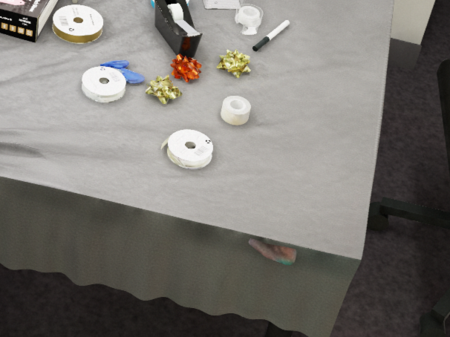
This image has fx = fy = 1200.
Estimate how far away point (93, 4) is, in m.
2.460
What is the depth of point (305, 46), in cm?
246.9
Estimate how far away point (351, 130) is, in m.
2.298
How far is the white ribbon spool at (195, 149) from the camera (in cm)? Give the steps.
Physical size ≈ 8.3 cm
Opposite edges: (167, 149), (213, 149)
Apparent size = 213 - 167 = 46 px
Distance = focal length × physical size / apparent size = 1200 × 8.3 / 46 = 216.5 cm
